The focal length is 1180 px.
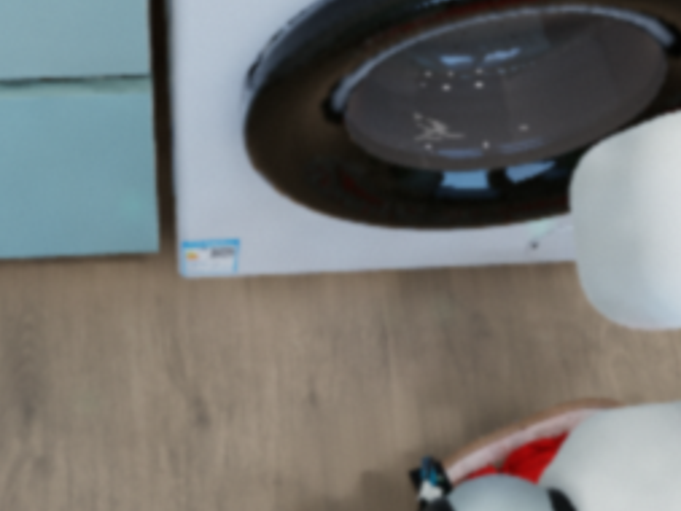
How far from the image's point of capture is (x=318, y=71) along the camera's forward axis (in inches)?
37.06

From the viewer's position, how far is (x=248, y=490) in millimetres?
1370

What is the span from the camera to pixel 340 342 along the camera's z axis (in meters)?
1.45

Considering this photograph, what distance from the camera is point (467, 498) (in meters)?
0.69

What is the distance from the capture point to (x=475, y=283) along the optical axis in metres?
1.50

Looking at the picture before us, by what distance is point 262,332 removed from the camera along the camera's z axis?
4.742 feet

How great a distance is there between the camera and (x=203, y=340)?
1.43m
